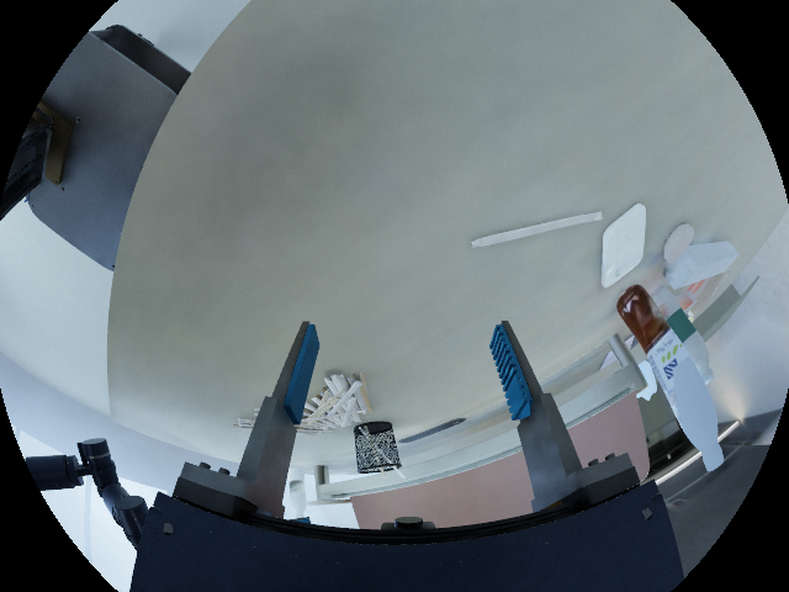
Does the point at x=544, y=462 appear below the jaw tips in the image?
yes
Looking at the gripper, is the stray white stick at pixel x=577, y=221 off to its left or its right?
right
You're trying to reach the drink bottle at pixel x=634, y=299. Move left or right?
right
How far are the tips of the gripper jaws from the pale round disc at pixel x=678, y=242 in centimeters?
43.9
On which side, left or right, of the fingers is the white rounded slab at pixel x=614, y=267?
right
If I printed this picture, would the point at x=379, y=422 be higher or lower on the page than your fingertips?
lower
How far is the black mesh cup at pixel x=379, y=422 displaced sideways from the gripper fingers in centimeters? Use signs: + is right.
-3.7
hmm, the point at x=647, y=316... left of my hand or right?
right
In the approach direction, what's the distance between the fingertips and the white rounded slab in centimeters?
14.0
